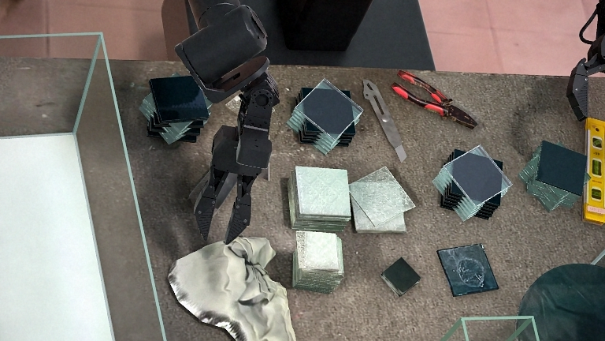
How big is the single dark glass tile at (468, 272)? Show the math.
Real size ≈ 9.2 cm
Endpoints: (458, 246), (476, 293)
Apparent size = √((476 − 458)² + (293 − 246)²) = 50 px
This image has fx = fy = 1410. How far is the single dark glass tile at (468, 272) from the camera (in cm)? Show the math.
Depth = focal length × real size ÷ apparent size = 1410 × 9.2 ÷ 50 = 259.4 cm
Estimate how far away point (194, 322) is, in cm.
228.7
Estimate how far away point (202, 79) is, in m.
2.128
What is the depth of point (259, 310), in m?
2.299
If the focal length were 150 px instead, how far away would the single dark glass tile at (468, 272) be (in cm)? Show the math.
Depth = focal length × real size ÷ apparent size = 150 × 9.2 ÷ 50 = 27.6 cm
